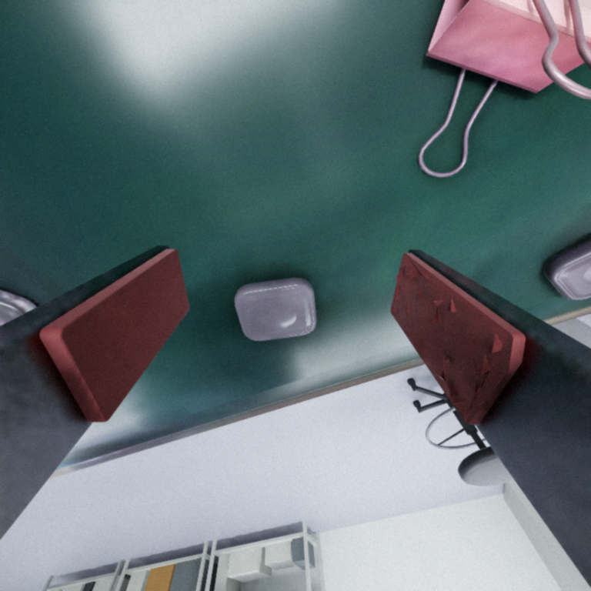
(1) Depth reading at the spot at (x=33, y=11)? Answer in centimetres. No need to be exact.
Solution: 9
(2) I'm trying to figure out if the spot at (x=565, y=94) or the spot at (x=385, y=425) is closer to the camera. Which?
Solution: spot at (x=565, y=94)
(3) From where this photo was taken, how far away is the spot at (x=159, y=146)? Answer in centimetres. No need to be exact.
Solution: 11
(4) Could you estimate how far the spot at (x=300, y=434) is from the camera? Answer in centimetres. No need to be exact.
Solution: 161
(5) Is it more than 6 cm from the camera to the spot at (x=222, y=208)? Reply YES or NO.
Solution: YES
(6) the spot at (x=325, y=122) further than 5.8 cm from cam
Reply YES or NO.
Solution: YES
(7) Can you estimate how far the spot at (x=565, y=94) is from the spot at (x=385, y=425)? Answer in centimetres. No need to be exact.
Solution: 184
